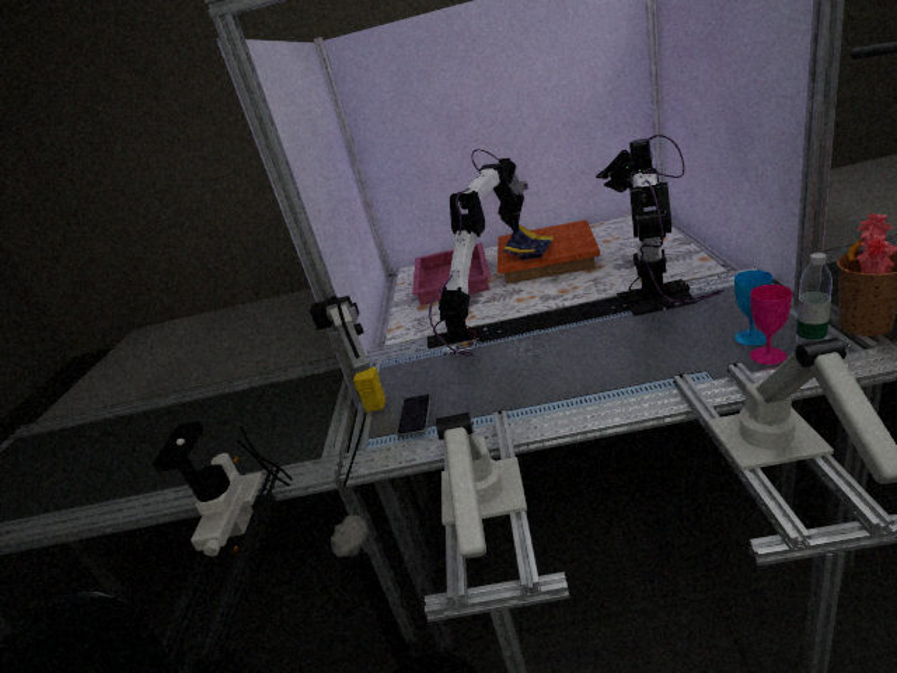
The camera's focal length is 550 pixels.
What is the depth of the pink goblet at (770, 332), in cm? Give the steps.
Real size ≈ 18.3 cm
Edge pixels: (770, 284), (770, 364)
Apparent size = 364 − 284 = 80 px
Depth = focal length × real size / apparent size = 550 × 18.3 / 80 = 125.8 cm
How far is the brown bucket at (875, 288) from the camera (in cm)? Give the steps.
Real size ≈ 26.5 cm
Edge pixels: (866, 220), (866, 336)
Apparent size = 336 − 220 = 116 px
Depth = focal length × real size / apparent size = 550 × 26.5 / 116 = 125.6 cm
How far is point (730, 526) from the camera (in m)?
1.802
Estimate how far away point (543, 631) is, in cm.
163.8
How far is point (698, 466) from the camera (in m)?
2.056
